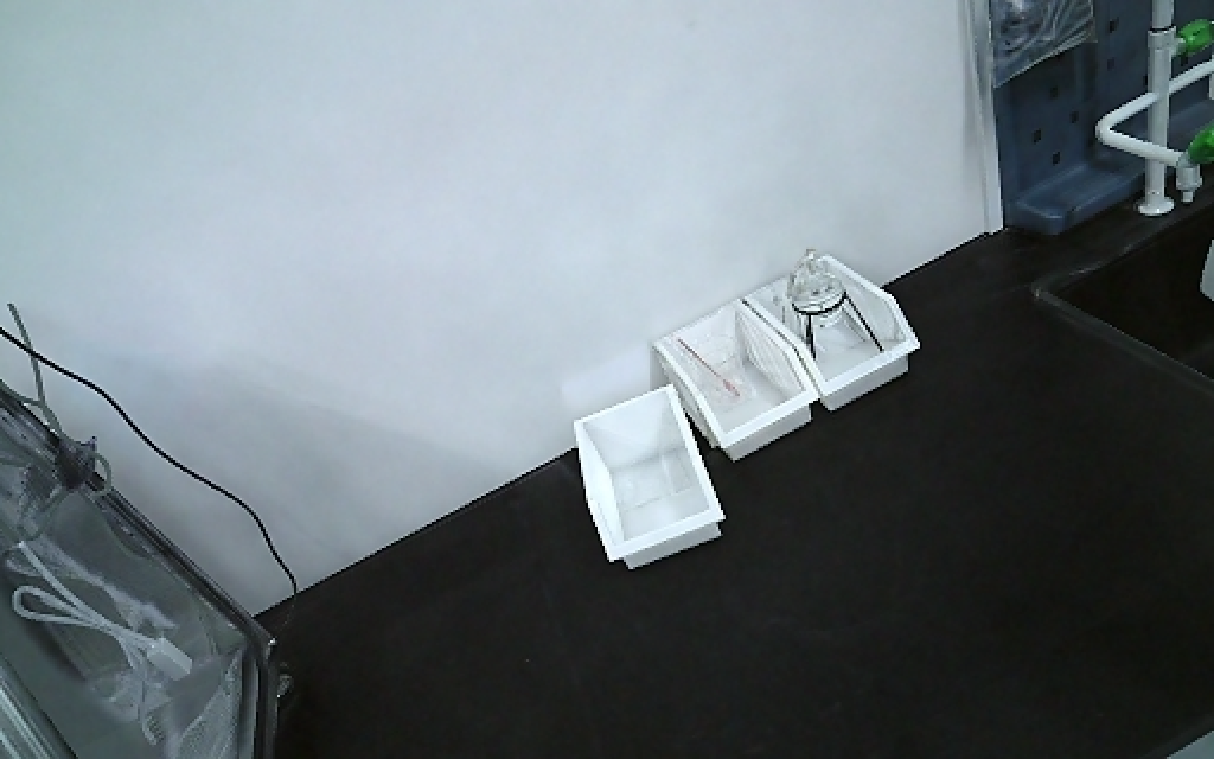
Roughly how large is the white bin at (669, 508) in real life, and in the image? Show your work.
Real span: about 23.2 cm
Opposite edges: (616, 405), (672, 554)
Span in pixels = sqrt((672 - 616)^2 + (554 - 405)^2) = 159 px
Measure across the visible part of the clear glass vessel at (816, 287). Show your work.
Real span: about 8.5 cm
Opposite edges: (794, 265), (834, 305)
Span in pixels = sqrt((834 - 794)^2 + (305 - 265)^2) = 57 px
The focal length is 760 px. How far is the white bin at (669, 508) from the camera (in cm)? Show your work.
Distance = focal length * real span / span in pixels = 760 * 23.2 / 159 = 110.9 cm
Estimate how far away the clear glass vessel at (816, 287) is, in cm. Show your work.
Distance = focal length * real span / span in pixels = 760 * 8.5 / 57 = 113.3 cm
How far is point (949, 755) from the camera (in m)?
0.725
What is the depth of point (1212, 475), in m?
0.844
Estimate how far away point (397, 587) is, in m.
1.169
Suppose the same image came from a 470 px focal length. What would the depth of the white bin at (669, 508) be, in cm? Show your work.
Distance = focal length * real span / span in pixels = 470 * 23.2 / 159 = 68.6 cm
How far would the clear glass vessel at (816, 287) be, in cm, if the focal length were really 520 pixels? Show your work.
Distance = focal length * real span / span in pixels = 520 * 8.5 / 57 = 77.5 cm
